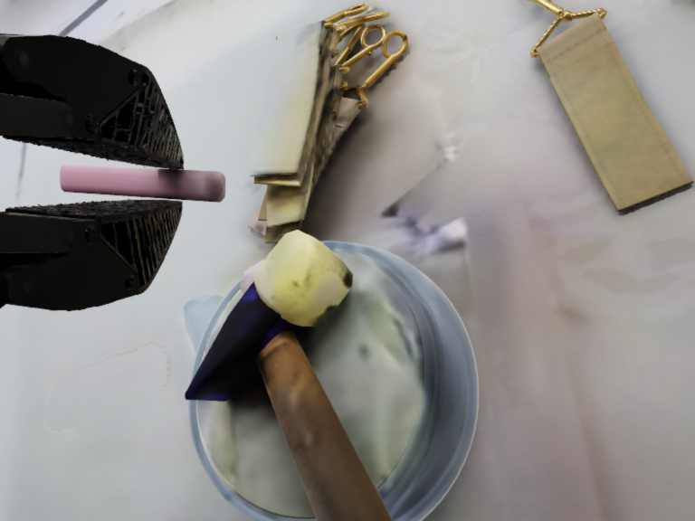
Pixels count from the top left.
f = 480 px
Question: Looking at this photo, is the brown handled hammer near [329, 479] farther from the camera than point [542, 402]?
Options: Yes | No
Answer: No

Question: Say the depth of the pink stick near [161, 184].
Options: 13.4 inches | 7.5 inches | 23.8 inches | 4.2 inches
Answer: 7.5 inches

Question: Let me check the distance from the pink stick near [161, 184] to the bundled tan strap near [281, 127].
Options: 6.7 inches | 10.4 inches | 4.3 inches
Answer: 4.3 inches

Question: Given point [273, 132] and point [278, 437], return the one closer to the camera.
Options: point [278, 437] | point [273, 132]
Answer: point [278, 437]

